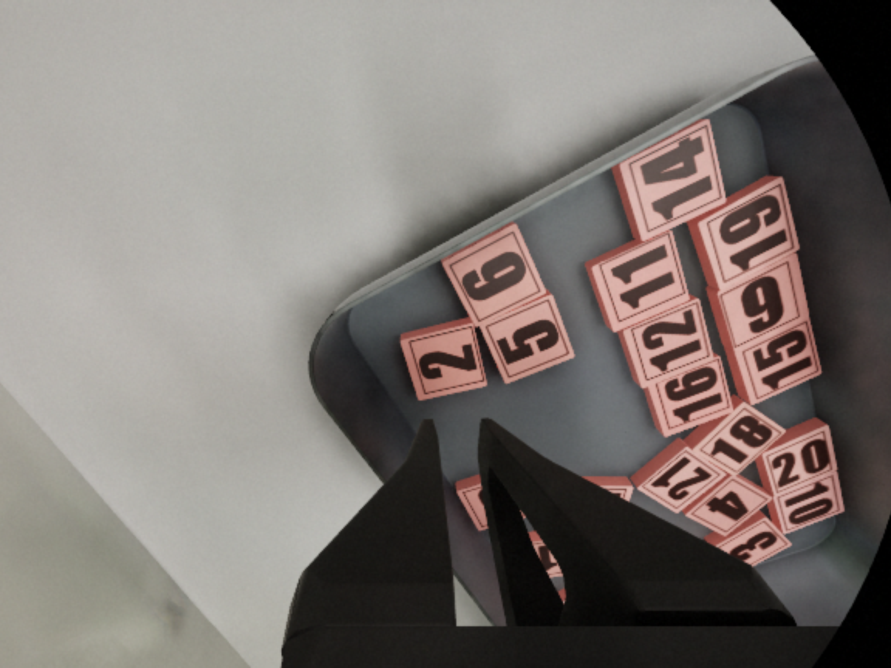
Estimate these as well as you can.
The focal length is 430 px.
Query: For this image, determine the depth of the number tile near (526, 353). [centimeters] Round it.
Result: The camera is 17 centimeters from the number tile near (526, 353).
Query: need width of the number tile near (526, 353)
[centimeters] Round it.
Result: Roughly 3 centimeters.
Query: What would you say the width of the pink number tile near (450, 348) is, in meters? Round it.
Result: Around 0.03 meters across.
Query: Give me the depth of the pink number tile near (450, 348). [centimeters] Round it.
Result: Depth: 17 centimeters.
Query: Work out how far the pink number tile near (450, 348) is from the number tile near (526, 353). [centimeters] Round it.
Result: My estimate is 3 centimeters.
